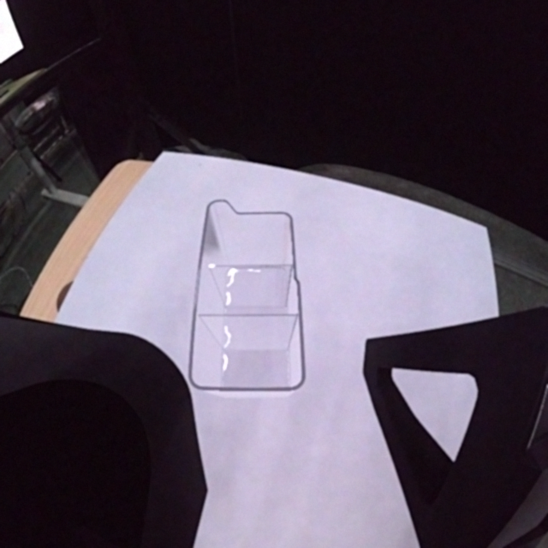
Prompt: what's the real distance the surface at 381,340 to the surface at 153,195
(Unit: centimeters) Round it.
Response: 34 centimeters.

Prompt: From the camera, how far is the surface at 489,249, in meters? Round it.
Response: 0.30 meters.

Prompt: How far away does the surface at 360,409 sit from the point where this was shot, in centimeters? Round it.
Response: 22 centimeters.

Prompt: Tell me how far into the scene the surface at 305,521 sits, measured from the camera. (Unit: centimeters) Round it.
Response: 17 centimeters.

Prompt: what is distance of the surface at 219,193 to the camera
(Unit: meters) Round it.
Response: 0.33 meters.

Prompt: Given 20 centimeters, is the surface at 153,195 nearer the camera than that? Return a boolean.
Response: False

